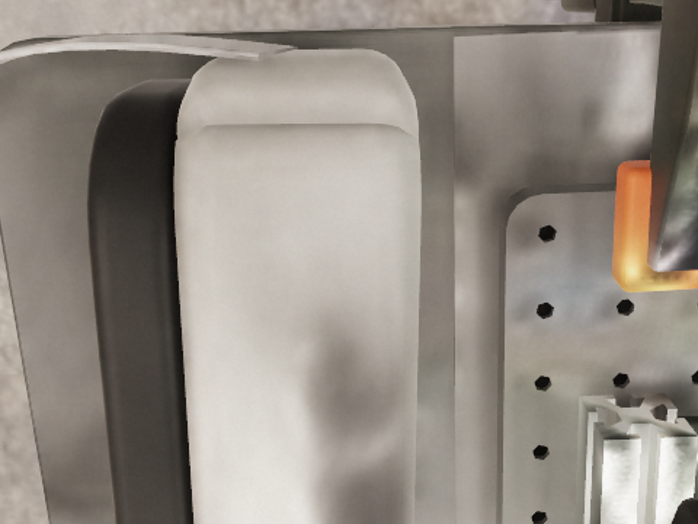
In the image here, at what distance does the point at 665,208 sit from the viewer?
22.9cm

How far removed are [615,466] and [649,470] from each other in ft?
0.06

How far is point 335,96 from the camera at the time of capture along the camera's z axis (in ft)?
0.60

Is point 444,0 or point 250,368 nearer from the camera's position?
point 250,368

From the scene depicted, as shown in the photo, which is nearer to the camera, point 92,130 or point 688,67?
point 688,67

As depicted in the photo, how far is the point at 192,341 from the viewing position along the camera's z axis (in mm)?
186

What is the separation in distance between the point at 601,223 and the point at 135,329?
0.483 feet

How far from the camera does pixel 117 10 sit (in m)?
1.20

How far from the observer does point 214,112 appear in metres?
0.18

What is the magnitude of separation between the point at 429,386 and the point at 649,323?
74mm

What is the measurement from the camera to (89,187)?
18.1 centimetres

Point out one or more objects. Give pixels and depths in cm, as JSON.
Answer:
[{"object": "headset", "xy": [211, 203], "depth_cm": 17.5}]

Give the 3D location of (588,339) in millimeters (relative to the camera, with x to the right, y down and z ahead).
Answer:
(77, 25, 272)

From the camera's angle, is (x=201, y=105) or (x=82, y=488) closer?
(x=201, y=105)

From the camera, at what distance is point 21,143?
26.2 cm

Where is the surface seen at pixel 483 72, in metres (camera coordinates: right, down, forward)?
(0.041, -0.058, 0.256)

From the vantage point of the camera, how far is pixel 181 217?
179mm

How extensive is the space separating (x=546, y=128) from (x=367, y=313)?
11.1 centimetres
